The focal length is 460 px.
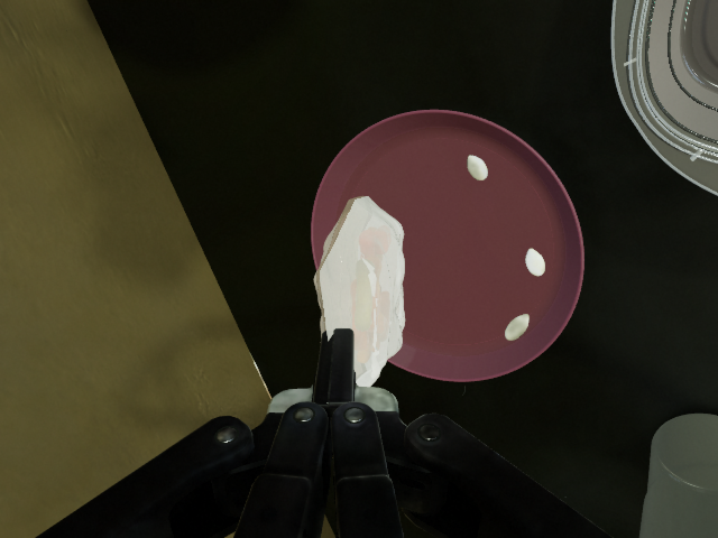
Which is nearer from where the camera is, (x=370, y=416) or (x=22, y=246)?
(x=370, y=416)

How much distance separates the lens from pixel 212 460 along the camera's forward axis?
0.346 ft

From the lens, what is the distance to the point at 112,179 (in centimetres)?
38.4

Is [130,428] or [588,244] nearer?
[588,244]

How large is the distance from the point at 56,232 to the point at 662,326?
0.413 metres

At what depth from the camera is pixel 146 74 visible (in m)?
0.399

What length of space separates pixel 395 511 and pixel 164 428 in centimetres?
33.7

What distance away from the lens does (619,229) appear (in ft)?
0.873

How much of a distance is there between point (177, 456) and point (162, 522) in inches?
0.53

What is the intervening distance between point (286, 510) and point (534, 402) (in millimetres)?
283

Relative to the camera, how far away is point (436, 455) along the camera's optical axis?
0.105m

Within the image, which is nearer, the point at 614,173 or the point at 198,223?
the point at 614,173

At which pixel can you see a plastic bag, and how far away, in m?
(356,243), 0.169 m

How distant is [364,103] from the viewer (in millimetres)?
314

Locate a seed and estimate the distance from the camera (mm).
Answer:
[512, 333], 313 mm

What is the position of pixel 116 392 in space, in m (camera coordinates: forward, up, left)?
(0.348, -0.094, 0.183)

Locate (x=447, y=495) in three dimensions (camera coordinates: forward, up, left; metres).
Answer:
(0.122, -0.060, -0.023)

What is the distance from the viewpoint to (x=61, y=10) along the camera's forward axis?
381mm

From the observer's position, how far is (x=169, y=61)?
0.382 metres
